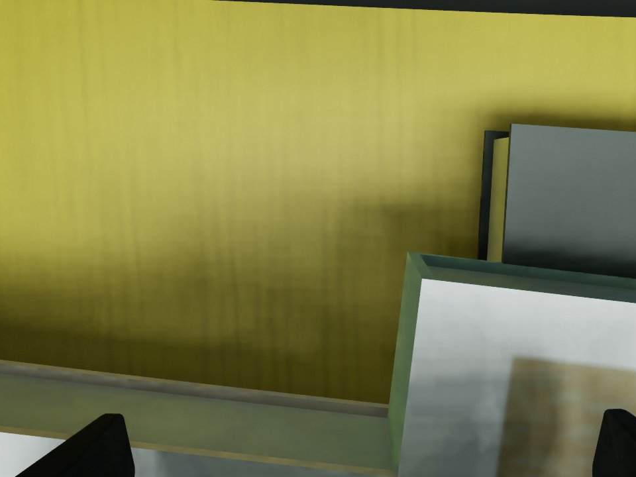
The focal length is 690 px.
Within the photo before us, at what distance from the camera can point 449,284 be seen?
121mm

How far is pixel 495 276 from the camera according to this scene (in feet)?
0.486

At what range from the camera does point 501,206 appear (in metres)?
0.172

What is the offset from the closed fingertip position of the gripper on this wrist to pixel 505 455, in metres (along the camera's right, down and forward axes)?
(0.027, 0.007, 0.012)

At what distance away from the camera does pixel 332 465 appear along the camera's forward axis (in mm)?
129

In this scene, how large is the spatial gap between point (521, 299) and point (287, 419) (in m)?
0.062

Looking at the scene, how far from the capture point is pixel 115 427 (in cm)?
10.9

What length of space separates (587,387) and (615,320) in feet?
0.043

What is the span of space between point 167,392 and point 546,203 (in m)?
0.097

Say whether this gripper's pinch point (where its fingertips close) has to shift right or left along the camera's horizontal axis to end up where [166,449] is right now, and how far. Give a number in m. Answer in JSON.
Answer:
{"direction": "left", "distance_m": 0.034}

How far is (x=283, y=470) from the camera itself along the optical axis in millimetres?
127

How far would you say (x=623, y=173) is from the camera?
0.149 m

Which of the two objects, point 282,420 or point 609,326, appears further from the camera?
point 282,420

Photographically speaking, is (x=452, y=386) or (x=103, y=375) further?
(x=103, y=375)

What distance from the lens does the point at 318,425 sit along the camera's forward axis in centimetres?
15.3

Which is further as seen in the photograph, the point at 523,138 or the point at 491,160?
the point at 491,160

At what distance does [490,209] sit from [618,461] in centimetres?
9.9

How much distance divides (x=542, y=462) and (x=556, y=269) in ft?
0.150

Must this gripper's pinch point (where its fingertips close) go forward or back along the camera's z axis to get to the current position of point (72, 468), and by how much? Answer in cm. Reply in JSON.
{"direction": "back", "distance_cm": 1.8}

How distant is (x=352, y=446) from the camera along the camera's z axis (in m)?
0.144

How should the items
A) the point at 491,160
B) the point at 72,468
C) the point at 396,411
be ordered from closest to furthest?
1. the point at 72,468
2. the point at 396,411
3. the point at 491,160

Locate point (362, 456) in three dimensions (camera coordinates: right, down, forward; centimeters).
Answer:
(0.9, 4.4, 13.9)

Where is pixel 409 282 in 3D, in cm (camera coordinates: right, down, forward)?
(1.9, 0.9, 14.4)

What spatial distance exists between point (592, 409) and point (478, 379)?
21 millimetres

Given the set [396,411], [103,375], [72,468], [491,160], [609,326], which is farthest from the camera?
[491,160]

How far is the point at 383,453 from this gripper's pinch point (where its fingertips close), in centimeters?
3.2

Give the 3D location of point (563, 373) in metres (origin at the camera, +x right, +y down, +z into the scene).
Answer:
(0.044, 0.024, 0.121)
